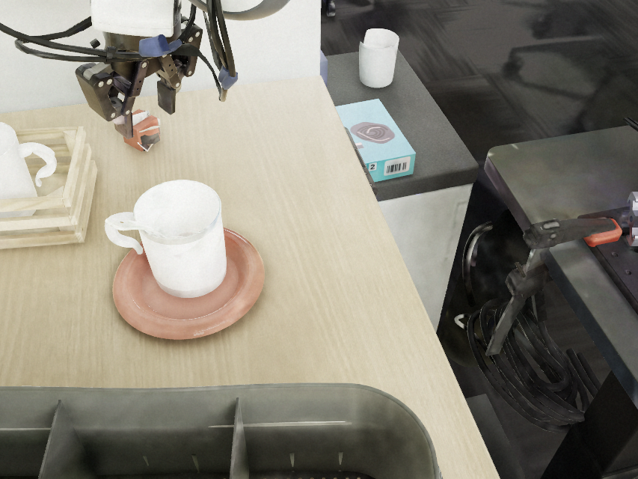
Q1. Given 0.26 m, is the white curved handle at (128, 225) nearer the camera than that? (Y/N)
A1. N

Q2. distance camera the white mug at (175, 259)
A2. approximately 0.542 m

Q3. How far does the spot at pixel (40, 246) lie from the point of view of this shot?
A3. approximately 0.633 m

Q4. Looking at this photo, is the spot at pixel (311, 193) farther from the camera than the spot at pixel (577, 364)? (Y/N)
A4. N

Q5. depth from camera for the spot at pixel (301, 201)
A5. approximately 0.678 m

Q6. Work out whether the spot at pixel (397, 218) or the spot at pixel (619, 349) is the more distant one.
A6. the spot at pixel (397, 218)

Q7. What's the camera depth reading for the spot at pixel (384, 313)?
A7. approximately 0.576 m

